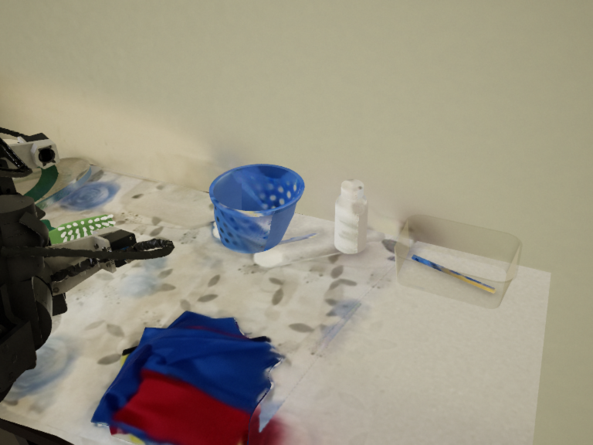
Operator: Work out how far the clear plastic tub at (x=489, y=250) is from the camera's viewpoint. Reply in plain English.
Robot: From where the picture was taken, the clear plastic tub at (x=489, y=250) is about 72.5 centimetres away.
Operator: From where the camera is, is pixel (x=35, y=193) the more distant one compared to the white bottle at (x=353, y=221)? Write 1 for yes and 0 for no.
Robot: 1
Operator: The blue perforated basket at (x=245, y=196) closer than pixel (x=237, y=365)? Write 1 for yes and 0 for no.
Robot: 0
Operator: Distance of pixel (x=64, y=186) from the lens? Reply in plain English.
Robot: The range from the camera to pixel (x=64, y=186) is 91.1 centimetres.
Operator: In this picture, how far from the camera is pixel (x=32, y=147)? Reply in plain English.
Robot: Pixel (x=32, y=147) appears at a camera distance of 70.8 centimetres.
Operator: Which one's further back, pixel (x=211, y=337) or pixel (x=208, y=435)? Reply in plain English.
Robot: In terms of distance to the camera, between pixel (x=211, y=337) and pixel (x=208, y=435) the larger belongs to pixel (x=211, y=337).
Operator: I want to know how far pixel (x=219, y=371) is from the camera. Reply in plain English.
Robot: The depth of pixel (x=219, y=371) is 57.7 centimetres.
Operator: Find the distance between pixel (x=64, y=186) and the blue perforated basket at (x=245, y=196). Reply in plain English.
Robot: The actual distance between pixel (x=64, y=186) and the blue perforated basket at (x=245, y=196) is close to 33.0 centimetres.
